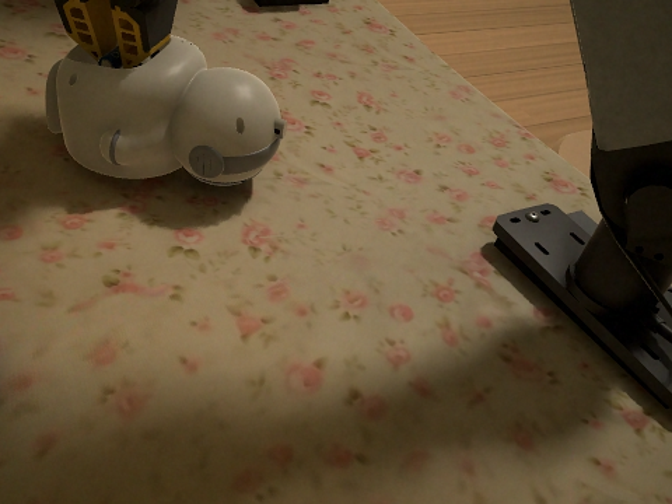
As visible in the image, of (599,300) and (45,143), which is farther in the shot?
(45,143)

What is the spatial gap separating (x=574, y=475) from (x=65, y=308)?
327mm

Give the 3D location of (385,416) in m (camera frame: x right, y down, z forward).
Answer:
(0.030, 0.101, 0.445)

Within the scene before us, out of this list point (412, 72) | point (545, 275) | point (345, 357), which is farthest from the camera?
point (412, 72)

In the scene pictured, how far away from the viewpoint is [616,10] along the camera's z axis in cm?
40.9

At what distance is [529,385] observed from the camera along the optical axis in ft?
1.60

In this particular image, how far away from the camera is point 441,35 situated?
2167 millimetres

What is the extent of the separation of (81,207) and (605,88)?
0.36m

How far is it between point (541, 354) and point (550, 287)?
62mm

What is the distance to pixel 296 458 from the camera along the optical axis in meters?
0.41

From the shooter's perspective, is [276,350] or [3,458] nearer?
[3,458]

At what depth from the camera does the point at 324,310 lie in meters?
0.50

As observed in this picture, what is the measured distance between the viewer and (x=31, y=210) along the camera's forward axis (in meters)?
0.51

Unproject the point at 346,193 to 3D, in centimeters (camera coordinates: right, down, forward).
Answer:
(0.9, -4.9, 61.3)

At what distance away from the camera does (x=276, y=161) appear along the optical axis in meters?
0.62

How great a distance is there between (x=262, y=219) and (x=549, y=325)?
0.23 metres

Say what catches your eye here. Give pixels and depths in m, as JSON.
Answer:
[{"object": "white rounded toy", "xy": [184, 104], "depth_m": 0.525}]

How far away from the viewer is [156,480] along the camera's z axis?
37.7 centimetres
